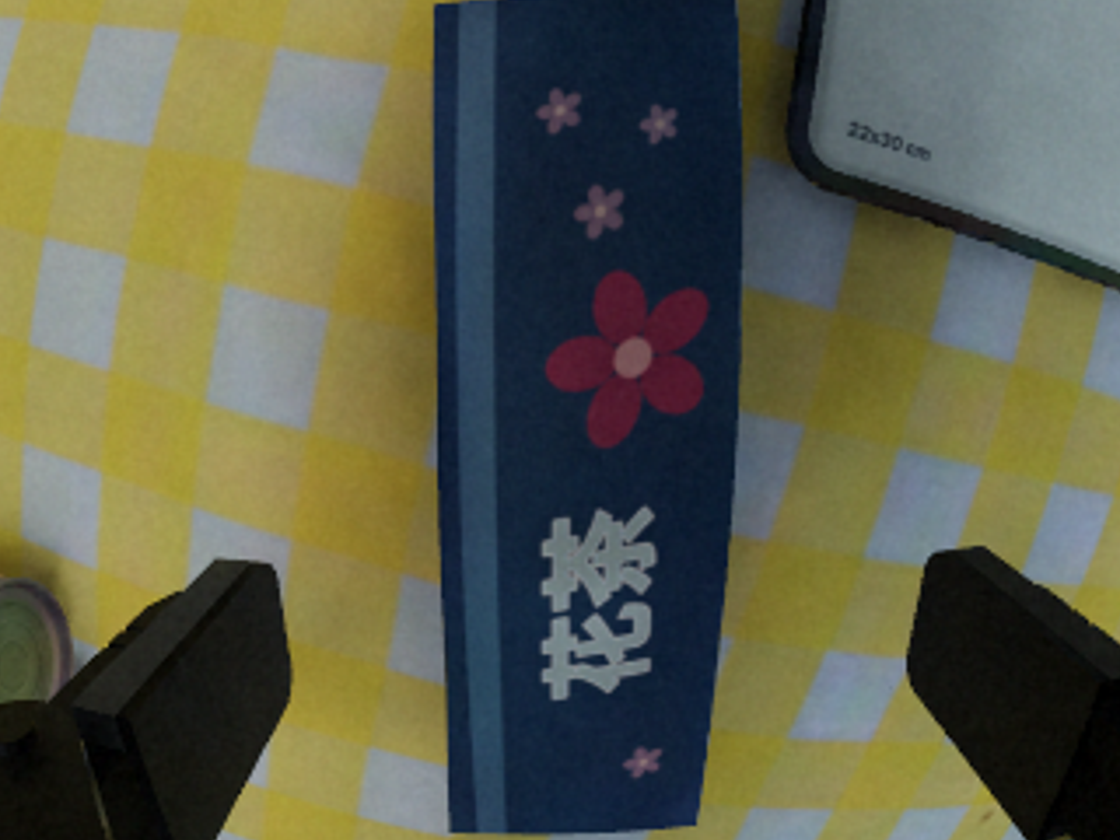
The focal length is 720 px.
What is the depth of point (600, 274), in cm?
11.4
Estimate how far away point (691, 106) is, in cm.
11.2
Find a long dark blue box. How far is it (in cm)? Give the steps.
Position in the image: (610, 344)
Endpoints: (437, 413), (737, 413)
Apparent size = 737 − 437 = 300 px
Physical size ≈ 5.0 cm
Distance = focal length × physical size / apparent size = 720 × 5.0 / 300 = 12.0 cm
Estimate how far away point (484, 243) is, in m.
0.113
